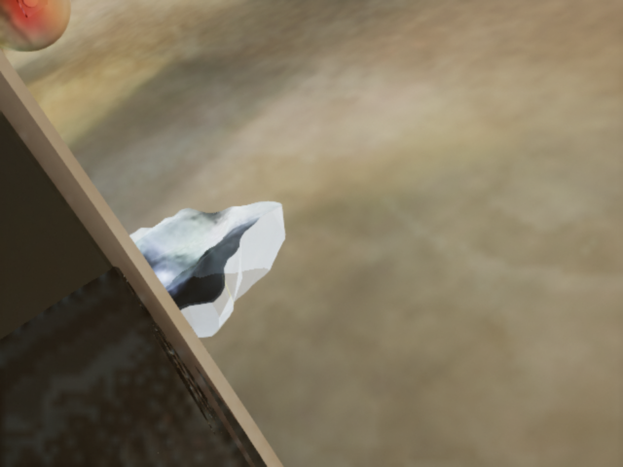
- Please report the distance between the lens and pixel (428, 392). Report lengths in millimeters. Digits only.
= 168
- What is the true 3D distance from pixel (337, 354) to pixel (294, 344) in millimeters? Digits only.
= 15
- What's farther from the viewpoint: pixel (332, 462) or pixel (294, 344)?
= pixel (294, 344)
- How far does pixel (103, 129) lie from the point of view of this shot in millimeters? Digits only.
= 366
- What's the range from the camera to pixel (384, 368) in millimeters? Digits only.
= 178
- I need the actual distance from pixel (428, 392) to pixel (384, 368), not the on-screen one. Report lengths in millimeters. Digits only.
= 15
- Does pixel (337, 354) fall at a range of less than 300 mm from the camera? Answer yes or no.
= yes
